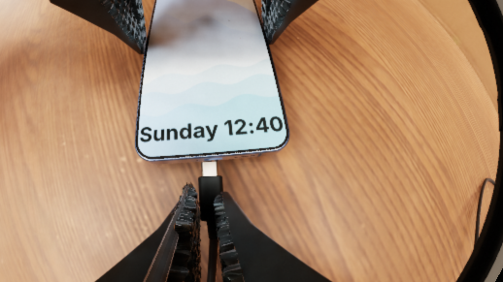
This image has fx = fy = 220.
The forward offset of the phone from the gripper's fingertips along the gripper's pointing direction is 47 mm.
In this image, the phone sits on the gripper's left.
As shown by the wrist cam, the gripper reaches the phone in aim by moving up.
